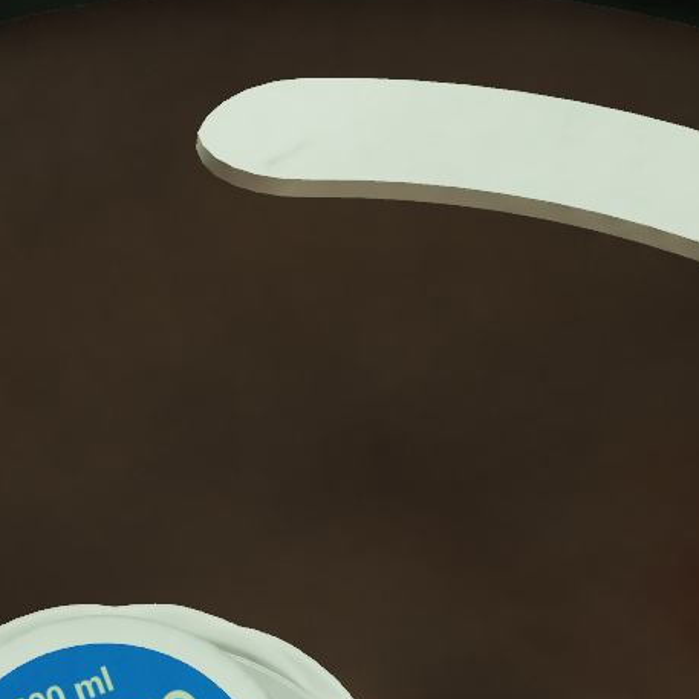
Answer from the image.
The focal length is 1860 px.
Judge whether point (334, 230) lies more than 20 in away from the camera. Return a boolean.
false

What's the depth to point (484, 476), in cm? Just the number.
23.5

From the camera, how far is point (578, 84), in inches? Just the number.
6.1

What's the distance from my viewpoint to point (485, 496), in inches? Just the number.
9.5

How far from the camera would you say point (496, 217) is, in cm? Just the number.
17.6

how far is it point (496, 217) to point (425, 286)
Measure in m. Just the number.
0.017

